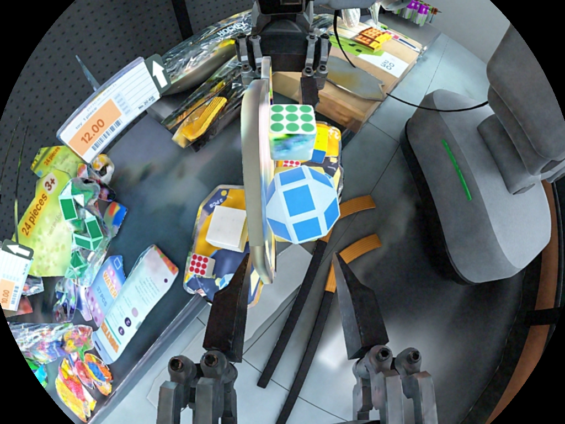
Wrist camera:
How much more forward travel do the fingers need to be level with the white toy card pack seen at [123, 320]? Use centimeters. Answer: 1.5 cm.
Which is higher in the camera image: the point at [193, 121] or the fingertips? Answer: The point at [193, 121].
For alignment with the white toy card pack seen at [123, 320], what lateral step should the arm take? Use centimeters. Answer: Left 29.4 cm.
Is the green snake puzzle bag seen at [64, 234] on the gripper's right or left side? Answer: Left.
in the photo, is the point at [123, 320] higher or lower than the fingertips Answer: Lower.
